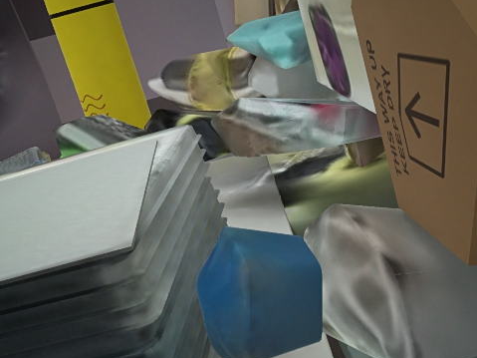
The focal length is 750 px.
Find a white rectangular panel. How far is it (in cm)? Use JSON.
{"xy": [100, 226], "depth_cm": 28.2}
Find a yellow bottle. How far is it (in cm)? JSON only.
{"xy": [108, 69], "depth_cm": 71.4}
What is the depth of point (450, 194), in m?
0.24
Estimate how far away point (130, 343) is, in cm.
28.5
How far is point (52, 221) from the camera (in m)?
0.31
